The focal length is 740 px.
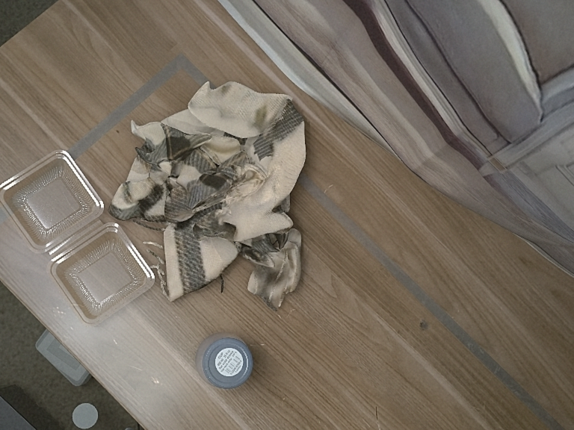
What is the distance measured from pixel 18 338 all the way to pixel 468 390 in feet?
4.16

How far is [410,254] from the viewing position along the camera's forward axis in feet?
4.17

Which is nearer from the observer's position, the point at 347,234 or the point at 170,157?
the point at 170,157

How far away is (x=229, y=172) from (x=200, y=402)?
1.221ft

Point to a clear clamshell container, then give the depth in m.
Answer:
(105,254), 1.202 m

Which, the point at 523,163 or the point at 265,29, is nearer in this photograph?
the point at 523,163

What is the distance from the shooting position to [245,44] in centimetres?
129.3

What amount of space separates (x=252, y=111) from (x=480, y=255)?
1.529 ft

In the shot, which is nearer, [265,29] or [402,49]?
[402,49]

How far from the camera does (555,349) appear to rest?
127.9cm

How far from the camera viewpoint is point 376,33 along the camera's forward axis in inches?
42.52

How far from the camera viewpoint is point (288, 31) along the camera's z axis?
124.5cm

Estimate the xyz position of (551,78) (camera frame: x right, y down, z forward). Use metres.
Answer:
(0.309, -0.160, 0.867)

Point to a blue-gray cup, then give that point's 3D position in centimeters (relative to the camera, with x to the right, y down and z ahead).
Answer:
(226, 349), at (-8.5, 19.0, 104.7)

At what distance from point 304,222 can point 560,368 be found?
508mm

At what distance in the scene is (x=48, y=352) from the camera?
74.05 inches

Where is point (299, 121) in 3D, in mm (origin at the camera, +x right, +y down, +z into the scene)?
(20, -154, 1218)

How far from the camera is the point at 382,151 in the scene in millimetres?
1295

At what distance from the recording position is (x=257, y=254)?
120.3cm
